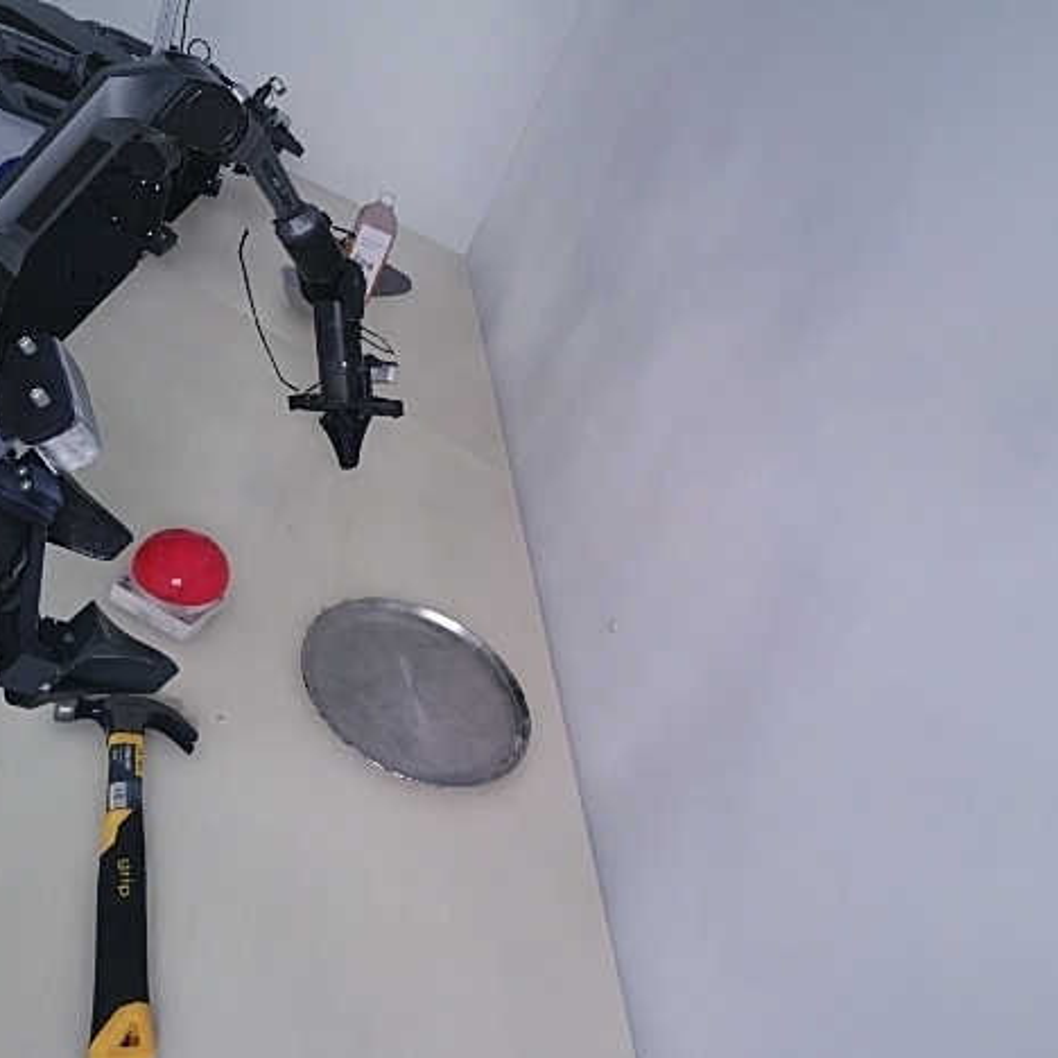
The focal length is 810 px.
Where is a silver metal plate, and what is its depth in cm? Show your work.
Location: (371, 670)
Edge pixels: (312, 624), (519, 762)
Size in the image = √((519 − 312)² + (762 − 624)²) = 249 px
Real size ≈ 26.0 cm
Depth = focal length × real size / size in the image = 810 × 26.0 / 249 = 84.6 cm
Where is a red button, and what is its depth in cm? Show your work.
Location: (163, 579)
Edge pixels: (149, 623), (207, 536)
Size in the image = √((207 − 149)² + (623 − 536)²) = 105 px
Real size ≈ 9.6 cm
Depth = focal length × real size / size in the image = 810 × 9.6 / 105 = 74.1 cm
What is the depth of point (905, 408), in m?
0.614
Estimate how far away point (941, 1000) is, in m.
0.443
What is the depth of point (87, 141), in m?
0.750
